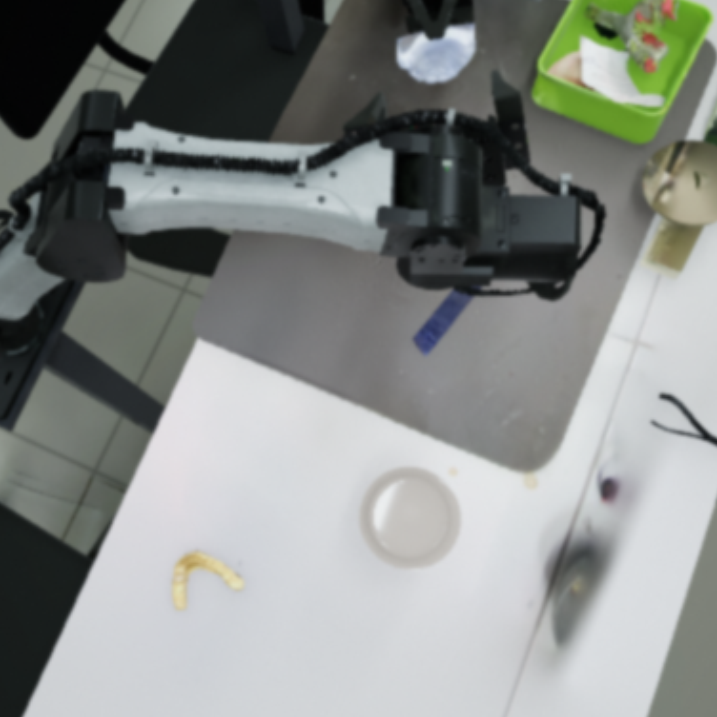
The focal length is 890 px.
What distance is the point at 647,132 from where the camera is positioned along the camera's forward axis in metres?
0.931

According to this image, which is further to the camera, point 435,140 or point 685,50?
point 685,50

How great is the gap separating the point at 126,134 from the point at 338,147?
0.445ft

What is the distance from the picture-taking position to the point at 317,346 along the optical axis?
0.927m

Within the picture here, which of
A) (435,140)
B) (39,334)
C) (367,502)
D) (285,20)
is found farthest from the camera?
(285,20)

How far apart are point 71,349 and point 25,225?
0.388 meters

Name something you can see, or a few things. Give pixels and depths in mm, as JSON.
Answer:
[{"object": "lavender dental model", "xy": [445, 50], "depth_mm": 850}, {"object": "white paper note", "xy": [613, 73], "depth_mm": 952}]

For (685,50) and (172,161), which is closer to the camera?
(172,161)

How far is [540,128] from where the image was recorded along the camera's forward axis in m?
0.973

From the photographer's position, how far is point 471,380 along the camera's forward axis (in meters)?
0.906

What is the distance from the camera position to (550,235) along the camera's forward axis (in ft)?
2.028

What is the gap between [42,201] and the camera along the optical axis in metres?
0.648

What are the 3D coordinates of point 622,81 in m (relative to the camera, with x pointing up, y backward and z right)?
(0.295, -0.961, 0.277)

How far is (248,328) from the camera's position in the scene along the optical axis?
36.91 inches

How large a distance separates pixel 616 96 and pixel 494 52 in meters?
0.163

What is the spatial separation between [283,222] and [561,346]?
42.2cm

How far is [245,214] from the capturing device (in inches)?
22.42

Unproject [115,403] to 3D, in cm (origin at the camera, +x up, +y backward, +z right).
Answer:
(-6.1, -120.7, -33.8)
